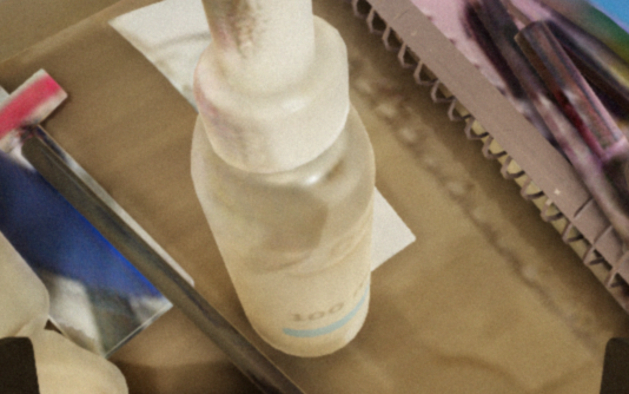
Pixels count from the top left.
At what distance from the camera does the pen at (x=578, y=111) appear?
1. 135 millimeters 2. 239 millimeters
2.

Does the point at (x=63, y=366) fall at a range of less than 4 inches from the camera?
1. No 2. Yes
1.

